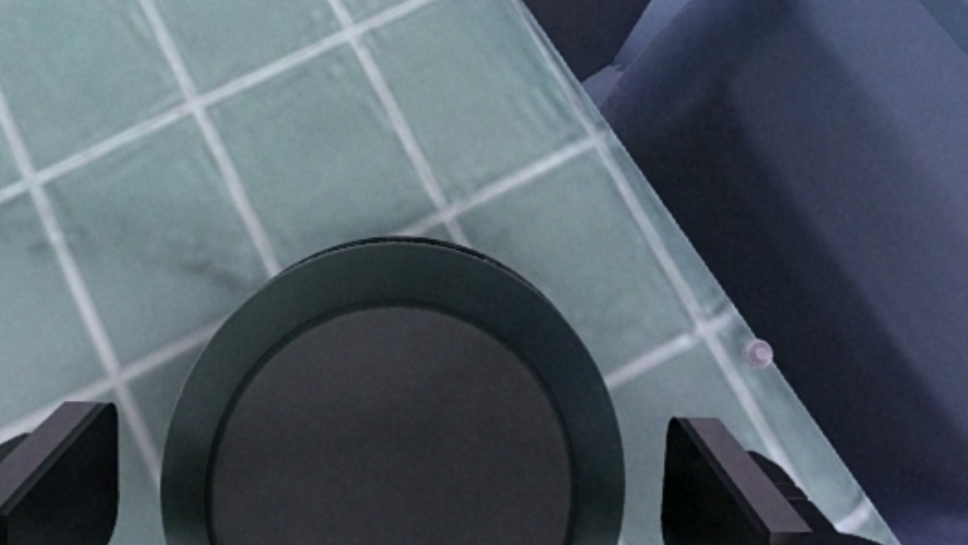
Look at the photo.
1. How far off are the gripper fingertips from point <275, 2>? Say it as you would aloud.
One hundred nine millimetres
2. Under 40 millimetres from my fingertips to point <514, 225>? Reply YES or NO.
NO
